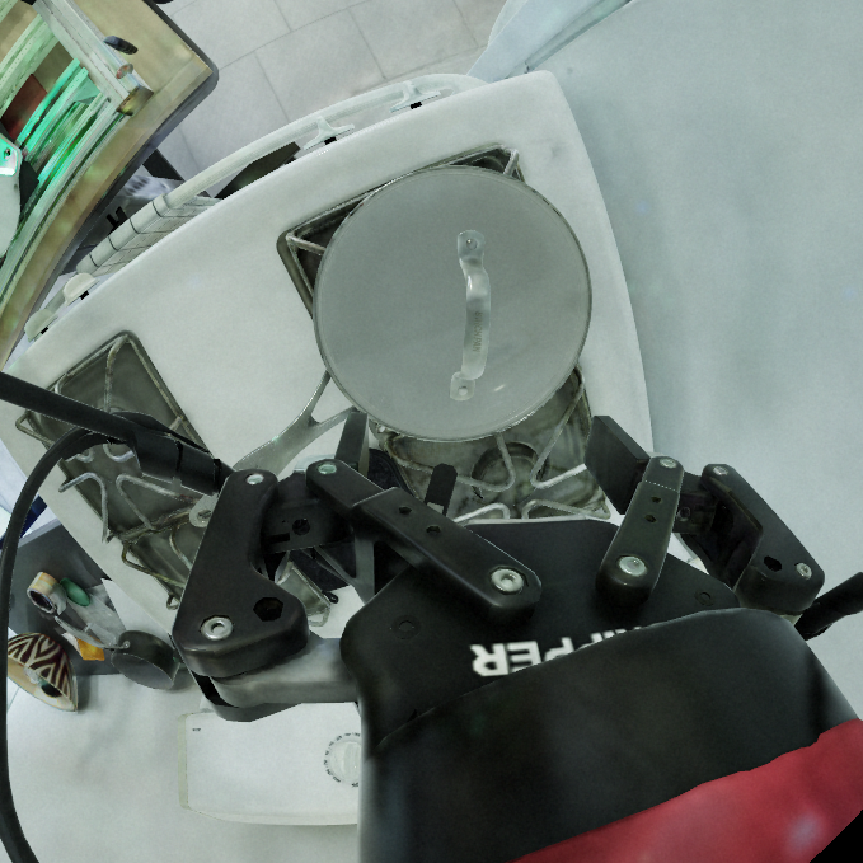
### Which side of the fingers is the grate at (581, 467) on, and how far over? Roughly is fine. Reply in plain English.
Something like 17 cm to the right.

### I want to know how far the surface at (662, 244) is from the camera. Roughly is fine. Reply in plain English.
The surface at (662, 244) sits about 33 cm away.

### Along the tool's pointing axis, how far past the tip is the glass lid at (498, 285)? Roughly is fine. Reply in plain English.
13 cm forward.

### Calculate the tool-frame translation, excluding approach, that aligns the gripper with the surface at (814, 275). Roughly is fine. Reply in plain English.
The alignment correction needed for the surface at (814, 275) in the gripper frame is 22 cm to the right and 8 cm up.

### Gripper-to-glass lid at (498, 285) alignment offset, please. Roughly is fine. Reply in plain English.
Roughly 4 cm to the right and 4 cm up.

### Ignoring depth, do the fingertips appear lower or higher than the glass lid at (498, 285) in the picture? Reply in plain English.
The fingertips are lower in the picture.

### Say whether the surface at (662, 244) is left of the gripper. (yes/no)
No

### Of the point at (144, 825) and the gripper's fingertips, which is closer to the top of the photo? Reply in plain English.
The gripper's fingertips are closer to the top edge than the point at (144, 825).

